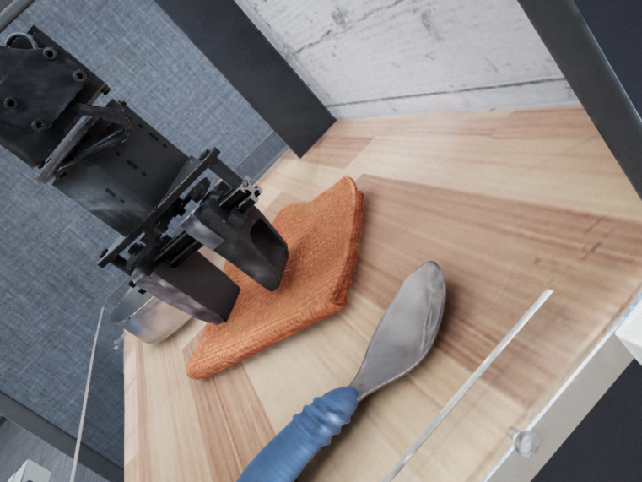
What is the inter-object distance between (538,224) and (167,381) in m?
0.217

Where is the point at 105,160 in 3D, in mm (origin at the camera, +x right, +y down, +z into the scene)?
(-90, -34, 225)

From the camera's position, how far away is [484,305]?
0.163 meters

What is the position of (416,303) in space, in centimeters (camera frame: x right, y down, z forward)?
(3.2, 2.1, 18.0)

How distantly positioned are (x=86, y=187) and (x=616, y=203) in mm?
199

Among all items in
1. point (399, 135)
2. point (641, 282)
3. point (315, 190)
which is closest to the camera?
point (641, 282)

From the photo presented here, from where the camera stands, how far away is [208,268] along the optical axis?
10.86 inches

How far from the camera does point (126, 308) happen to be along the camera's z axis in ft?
1.267

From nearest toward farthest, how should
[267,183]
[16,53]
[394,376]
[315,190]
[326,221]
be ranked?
1. [394,376]
2. [16,53]
3. [326,221]
4. [315,190]
5. [267,183]

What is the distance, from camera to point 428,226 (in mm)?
219

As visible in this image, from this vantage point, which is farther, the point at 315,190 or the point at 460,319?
the point at 315,190

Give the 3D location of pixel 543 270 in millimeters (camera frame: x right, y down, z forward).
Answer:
(65, 9, 156)

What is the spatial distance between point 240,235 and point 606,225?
13.8cm

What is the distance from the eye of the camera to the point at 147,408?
29.2 cm

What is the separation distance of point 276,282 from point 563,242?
0.126m

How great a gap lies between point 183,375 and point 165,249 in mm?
76

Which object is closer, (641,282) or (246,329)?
(641,282)

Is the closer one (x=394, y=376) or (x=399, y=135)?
(x=394, y=376)

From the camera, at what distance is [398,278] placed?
207mm

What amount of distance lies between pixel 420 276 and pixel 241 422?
0.310 ft

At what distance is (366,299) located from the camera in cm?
21.3

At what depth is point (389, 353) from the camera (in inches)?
6.91

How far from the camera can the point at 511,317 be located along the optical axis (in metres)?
0.152
